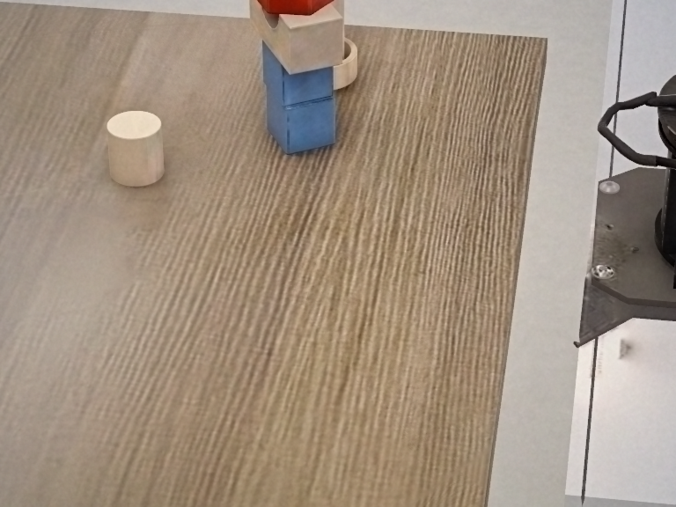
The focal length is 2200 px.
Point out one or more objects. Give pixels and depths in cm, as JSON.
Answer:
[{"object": "blue cube", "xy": [320, 129], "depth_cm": 117.0}, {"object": "short cream cylinder", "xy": [142, 128], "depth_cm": 113.7}, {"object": "wooden arch block", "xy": [321, 37], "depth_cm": 112.1}]

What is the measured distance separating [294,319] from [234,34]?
286 millimetres

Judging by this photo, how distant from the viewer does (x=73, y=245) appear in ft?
3.614

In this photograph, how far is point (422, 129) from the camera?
46.97 inches

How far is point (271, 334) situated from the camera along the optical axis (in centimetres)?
103.9

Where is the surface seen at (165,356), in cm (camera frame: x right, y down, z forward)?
(-8.1, 4.8, 102.5)

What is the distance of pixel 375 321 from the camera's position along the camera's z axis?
3.435ft

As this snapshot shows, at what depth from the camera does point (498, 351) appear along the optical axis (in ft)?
3.370

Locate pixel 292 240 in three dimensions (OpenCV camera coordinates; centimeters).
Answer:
(-2.3, -0.6, 110.4)

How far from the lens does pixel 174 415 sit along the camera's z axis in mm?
989

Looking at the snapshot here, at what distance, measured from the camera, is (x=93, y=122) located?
120.0 cm

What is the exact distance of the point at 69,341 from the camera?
103.5 cm

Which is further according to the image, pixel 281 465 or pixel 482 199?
pixel 482 199

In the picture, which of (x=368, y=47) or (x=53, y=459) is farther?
(x=368, y=47)

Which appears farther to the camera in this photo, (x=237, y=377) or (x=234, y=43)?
(x=234, y=43)

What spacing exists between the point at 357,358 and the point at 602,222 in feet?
0.543

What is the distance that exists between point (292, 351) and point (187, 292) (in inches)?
2.79

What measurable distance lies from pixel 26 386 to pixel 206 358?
84mm
